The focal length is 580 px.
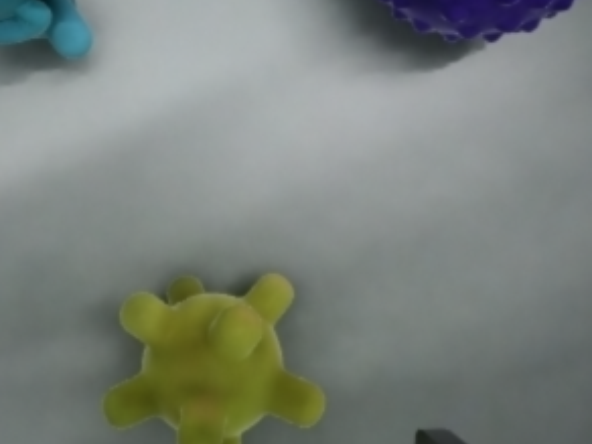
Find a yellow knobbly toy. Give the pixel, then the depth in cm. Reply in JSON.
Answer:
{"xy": [219, 398], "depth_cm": 18.3}

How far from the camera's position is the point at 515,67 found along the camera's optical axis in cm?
24.4

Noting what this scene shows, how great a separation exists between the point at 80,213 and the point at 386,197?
12.4 cm

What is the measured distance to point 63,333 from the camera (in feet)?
0.755

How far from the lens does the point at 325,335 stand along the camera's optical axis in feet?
0.801

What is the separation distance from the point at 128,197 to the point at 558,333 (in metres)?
0.185

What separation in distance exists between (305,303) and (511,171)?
9.9cm

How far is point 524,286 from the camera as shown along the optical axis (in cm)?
25.3

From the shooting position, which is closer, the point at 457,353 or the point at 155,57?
the point at 155,57

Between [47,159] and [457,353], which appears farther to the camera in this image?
[457,353]

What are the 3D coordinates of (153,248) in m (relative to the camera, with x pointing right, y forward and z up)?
(-0.058, 0.232, -0.011)

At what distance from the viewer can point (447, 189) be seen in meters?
0.245

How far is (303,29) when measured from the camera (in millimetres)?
232

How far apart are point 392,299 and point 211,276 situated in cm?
7.4

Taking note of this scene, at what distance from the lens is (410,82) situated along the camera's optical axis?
23.9 cm

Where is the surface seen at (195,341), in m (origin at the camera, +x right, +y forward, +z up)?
(-0.032, 0.185, -0.038)

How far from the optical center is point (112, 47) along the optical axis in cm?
22.2

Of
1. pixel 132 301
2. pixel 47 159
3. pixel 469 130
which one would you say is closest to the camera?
pixel 132 301
